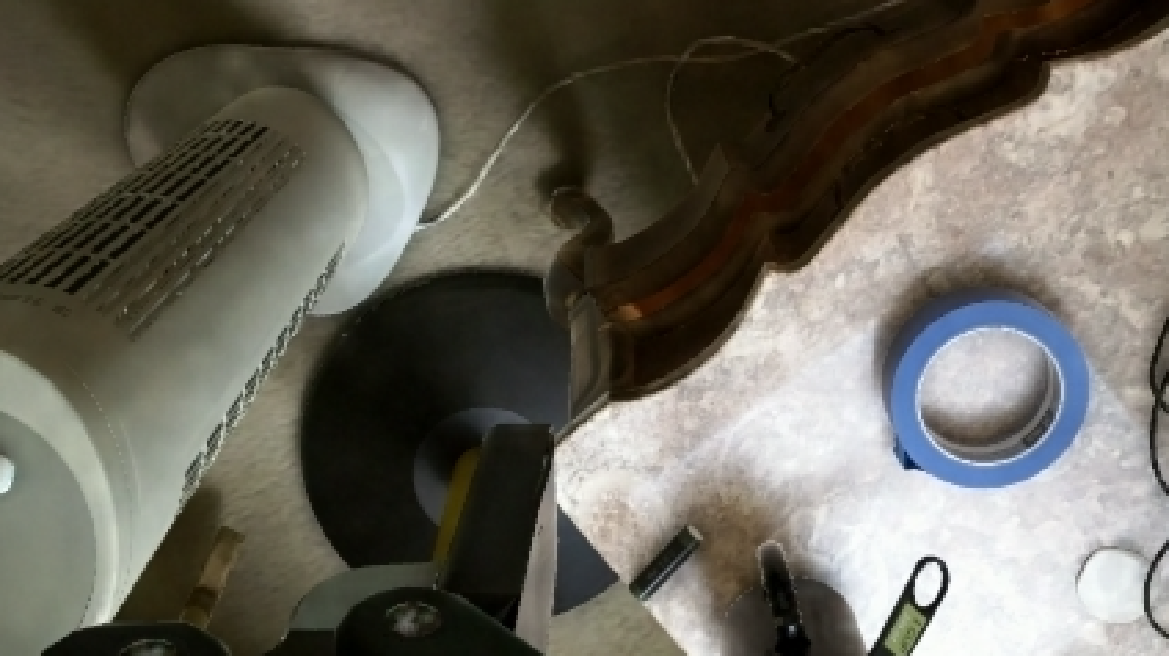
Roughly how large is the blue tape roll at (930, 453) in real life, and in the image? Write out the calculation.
True size: about 11.0 cm
Edge pixels: (882, 387), (1089, 387)
Size in pixels = 1089 - 882 = 207 px
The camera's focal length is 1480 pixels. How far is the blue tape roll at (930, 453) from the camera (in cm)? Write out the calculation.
Distance = focal length * true size / size in pixels = 1480 * 11.0 / 207 = 78.6 cm
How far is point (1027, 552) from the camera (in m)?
0.843
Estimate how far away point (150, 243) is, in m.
0.810
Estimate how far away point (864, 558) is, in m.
0.841
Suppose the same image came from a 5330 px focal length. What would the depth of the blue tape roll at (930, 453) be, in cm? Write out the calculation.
Distance = focal length * true size / size in pixels = 5330 * 11.0 / 207 = 283.2 cm
